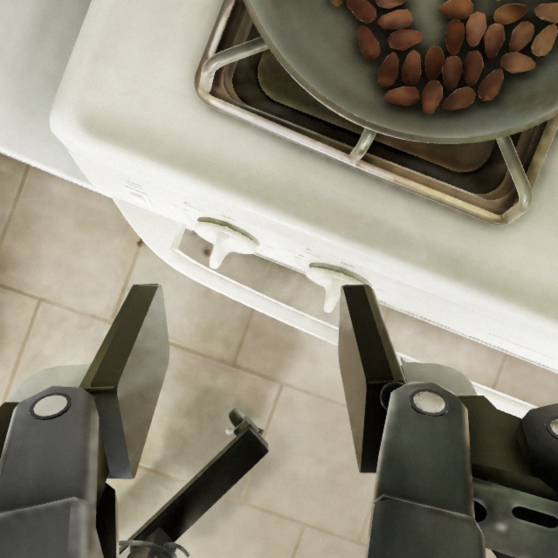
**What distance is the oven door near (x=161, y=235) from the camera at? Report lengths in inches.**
17.5 inches

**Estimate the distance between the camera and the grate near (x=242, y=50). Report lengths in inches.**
11.1 inches

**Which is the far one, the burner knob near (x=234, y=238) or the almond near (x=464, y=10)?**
the burner knob

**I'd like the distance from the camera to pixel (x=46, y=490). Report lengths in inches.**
2.5 inches

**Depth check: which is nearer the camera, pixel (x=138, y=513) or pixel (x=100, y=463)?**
pixel (x=100, y=463)

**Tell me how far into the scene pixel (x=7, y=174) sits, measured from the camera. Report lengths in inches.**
47.8 inches

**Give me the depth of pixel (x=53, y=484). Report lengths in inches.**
2.5 inches

